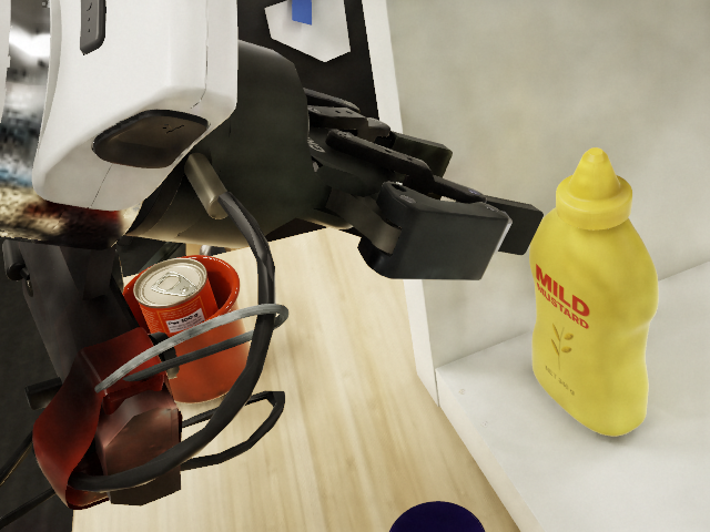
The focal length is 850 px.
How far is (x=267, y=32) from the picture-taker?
2.851 feet

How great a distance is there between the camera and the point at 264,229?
0.299m

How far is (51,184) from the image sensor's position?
235mm

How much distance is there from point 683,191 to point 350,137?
0.332m

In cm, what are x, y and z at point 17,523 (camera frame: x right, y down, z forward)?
(-74.1, 56.6, 186.8)

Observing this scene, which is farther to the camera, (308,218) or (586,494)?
(586,494)

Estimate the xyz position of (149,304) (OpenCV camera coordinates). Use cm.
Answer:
(-14.3, 2.7, 59.3)

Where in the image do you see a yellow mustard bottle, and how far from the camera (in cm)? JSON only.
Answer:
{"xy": [601, 268], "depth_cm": 43.6}

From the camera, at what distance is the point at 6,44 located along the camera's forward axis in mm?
223

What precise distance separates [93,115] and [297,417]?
1.384 ft

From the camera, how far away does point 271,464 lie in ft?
1.909

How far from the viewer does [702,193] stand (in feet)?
1.884

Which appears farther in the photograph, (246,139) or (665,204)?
(665,204)

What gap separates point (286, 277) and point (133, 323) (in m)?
0.457

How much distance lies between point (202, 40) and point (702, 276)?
1.621ft

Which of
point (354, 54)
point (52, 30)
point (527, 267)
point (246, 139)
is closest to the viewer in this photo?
point (52, 30)

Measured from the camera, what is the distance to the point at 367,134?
37.2cm

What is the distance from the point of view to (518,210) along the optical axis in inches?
13.92
